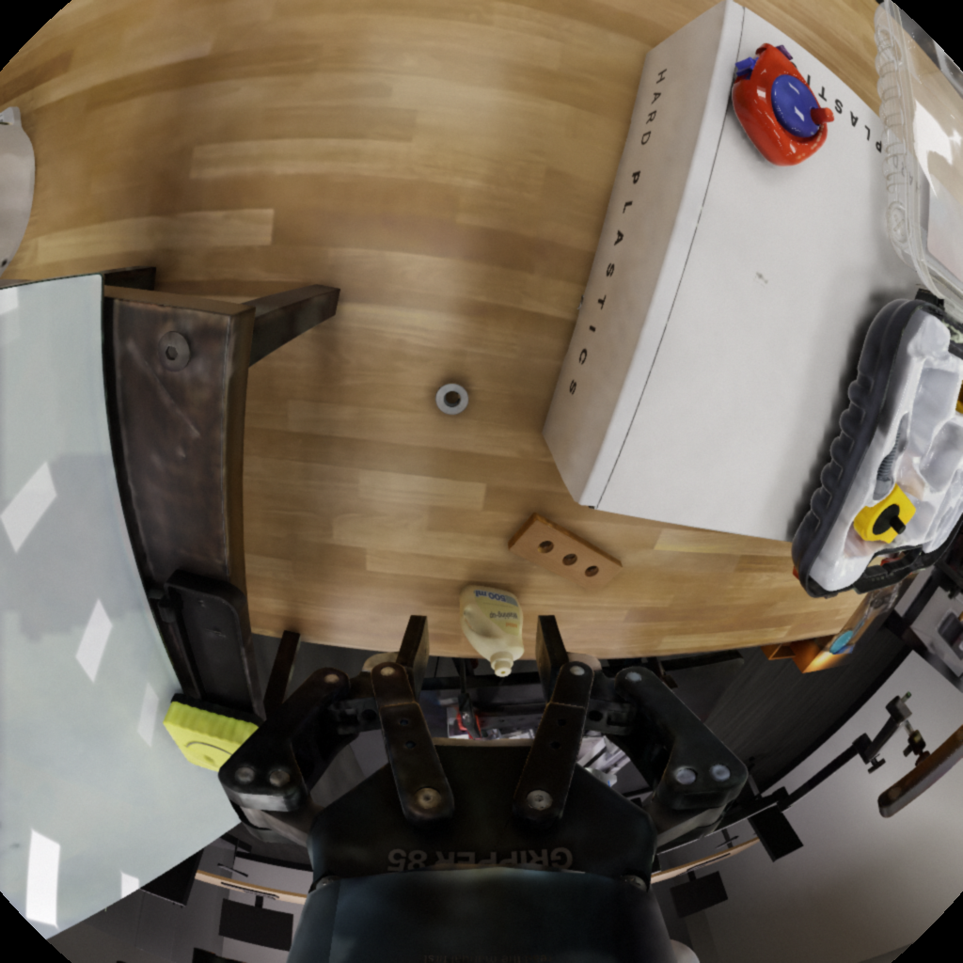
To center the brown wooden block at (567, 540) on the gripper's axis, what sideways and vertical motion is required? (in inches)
3.0 in right and 1.4 in down
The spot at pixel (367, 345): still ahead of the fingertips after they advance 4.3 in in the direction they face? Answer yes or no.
yes
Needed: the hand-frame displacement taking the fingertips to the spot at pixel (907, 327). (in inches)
10.1 in right, 6.2 in up and 0.7 in forward
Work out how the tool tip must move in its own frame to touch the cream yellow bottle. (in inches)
0.3 in right, 4.3 in down and 6.6 in forward
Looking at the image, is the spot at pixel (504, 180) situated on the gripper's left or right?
right
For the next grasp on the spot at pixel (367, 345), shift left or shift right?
left
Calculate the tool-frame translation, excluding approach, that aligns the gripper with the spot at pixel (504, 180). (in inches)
0.6 in right and 9.8 in up
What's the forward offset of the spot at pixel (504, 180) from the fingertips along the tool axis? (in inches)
5.0 in
